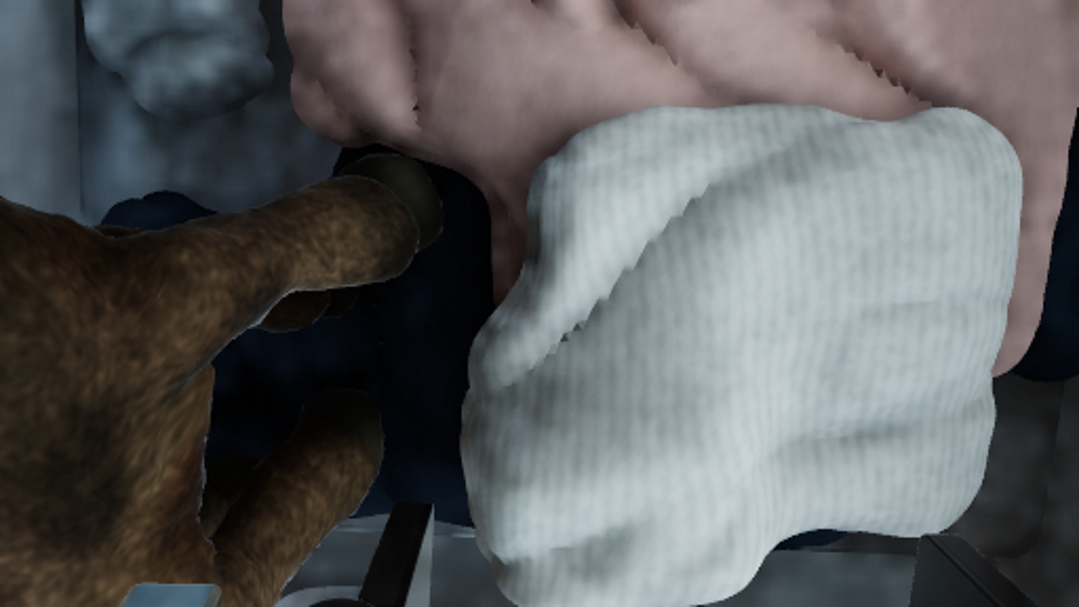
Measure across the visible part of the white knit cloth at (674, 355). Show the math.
Real size ≈ 14.3 cm
Opposite edges: (470, 355), (996, 355)
Apparent size = 996 − 470 = 526 px
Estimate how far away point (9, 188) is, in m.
0.26
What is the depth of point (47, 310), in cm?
15.5
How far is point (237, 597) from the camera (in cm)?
20.4
